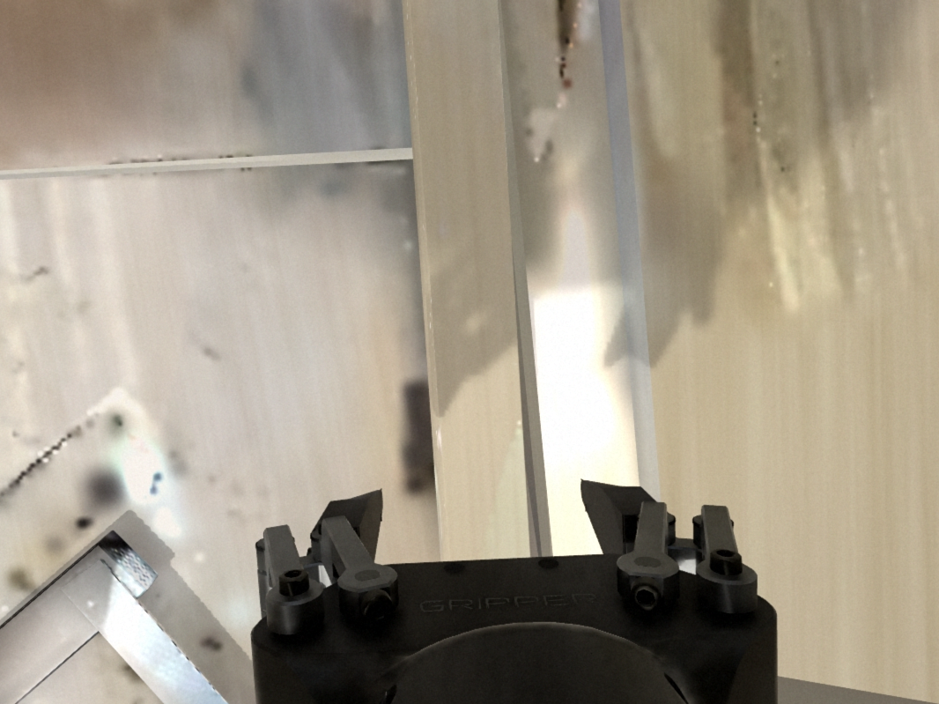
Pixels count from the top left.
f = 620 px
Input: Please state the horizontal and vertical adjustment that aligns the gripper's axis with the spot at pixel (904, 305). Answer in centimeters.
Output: 20.8 centimetres to the right, then 6.6 centimetres up
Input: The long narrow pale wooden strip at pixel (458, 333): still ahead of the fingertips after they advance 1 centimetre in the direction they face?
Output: yes
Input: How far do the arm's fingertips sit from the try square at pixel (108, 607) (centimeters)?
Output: about 16.0 centimetres
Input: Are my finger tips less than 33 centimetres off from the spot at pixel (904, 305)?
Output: yes
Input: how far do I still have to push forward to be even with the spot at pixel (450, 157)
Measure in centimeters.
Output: about 3.1 centimetres
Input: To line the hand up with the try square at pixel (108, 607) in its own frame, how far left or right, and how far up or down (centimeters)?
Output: 14.9 centimetres to the left, then 5.5 centimetres down
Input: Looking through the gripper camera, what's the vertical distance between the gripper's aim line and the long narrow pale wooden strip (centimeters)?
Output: 5.5 centimetres up
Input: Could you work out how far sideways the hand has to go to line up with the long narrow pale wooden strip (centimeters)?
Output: 0.7 centimetres to the left
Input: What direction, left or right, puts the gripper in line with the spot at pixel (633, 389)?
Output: right
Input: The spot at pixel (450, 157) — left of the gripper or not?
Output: yes
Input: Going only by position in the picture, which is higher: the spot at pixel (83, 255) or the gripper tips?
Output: the spot at pixel (83, 255)
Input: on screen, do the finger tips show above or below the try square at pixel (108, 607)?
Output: above
